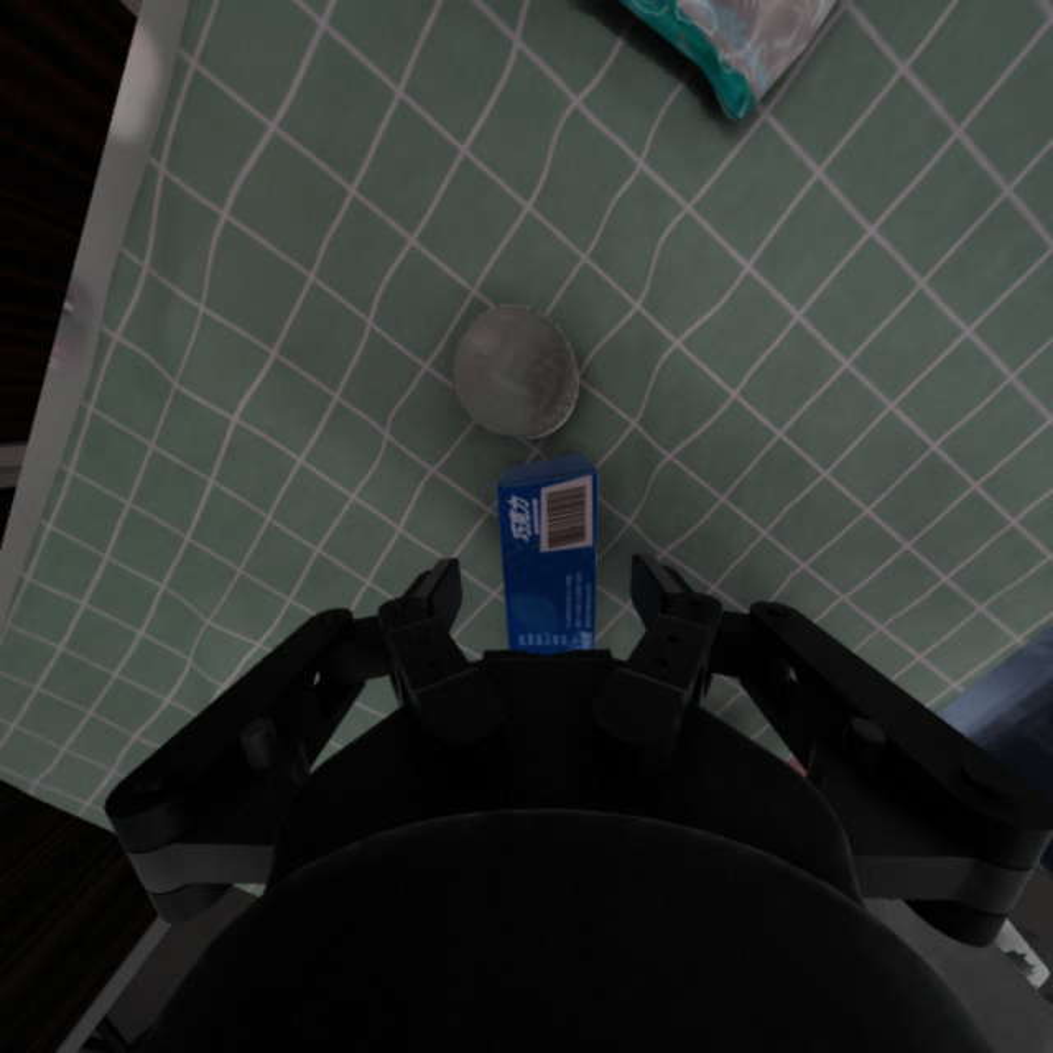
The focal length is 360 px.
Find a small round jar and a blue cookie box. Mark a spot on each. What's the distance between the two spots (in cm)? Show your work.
Small round jar: at (525, 392), depth ≈ 18.1 cm
Blue cookie box: at (532, 561), depth ≈ 18.4 cm
Offset in the image plane ≈ 8.6 cm
Depth offset = 18.4 - 18.1 = 0.3 cm
Straight-line distance = √(offset in the image plane² + depth offset²) = √(8.6² + 0.3²) = 8.6 cm
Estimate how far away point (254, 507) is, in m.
0.244
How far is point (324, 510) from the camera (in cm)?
24.3
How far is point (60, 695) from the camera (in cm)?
29.8
